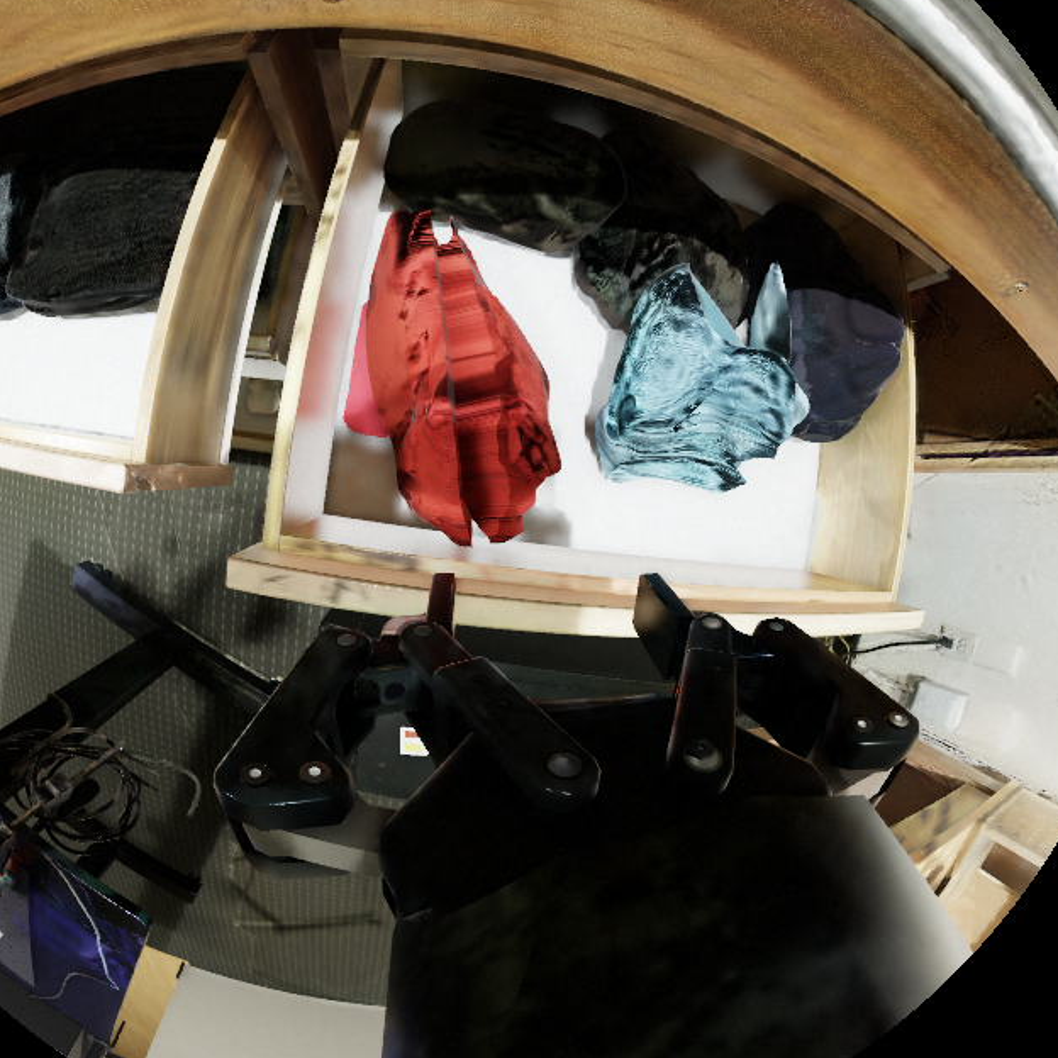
is the red cloth at [458, 333] over 10 cm wide
(Y/N) Y.
Could you estimate how far the red cloth at [458, 333] is from the camera, in centimeters? Leave out the unit. 37.9
how far is the red cloth at [458, 333] from the light blue cloth at [684, 421] in real life
Use centimeters. Leave out the unit. 20.5
distance camera the folded blue-grey cloth at [5, 200]
Use centimeters. Leave out the unit. 28.3
